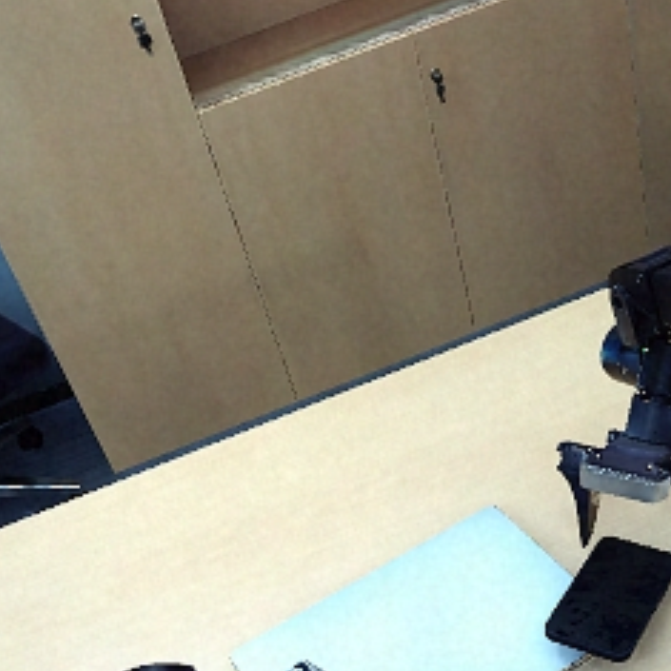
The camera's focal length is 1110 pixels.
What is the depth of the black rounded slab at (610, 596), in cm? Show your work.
Real size ≈ 8.2 cm
Endpoints: (574, 577), (650, 617)
Size in pixels = sqrt((650 - 574)^2 + (617 - 577)^2) = 86 px
Distance from the camera = focal length * real size / size in pixels = 1110 * 8.2 / 86 = 105.8 cm
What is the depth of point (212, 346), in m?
2.617
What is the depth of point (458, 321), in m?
2.770
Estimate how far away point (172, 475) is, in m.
1.407
